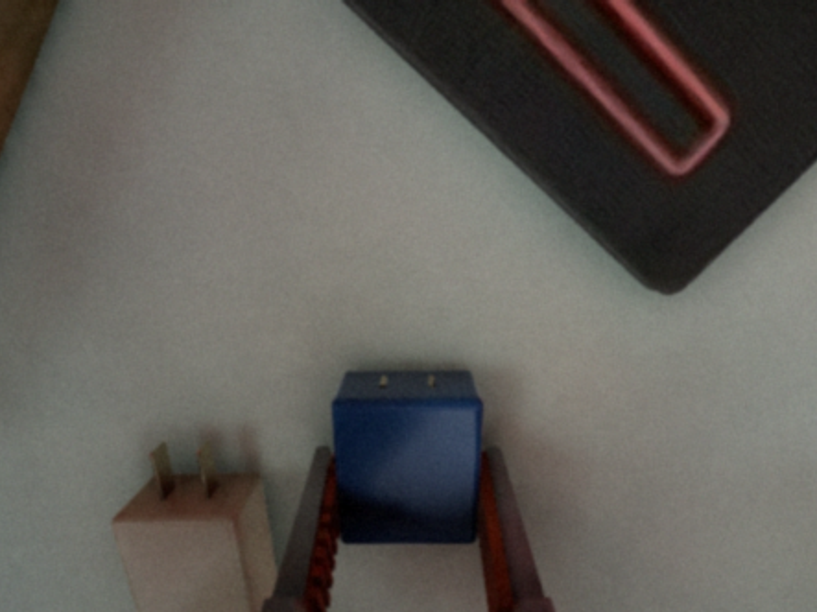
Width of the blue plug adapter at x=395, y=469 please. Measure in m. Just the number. 0.036
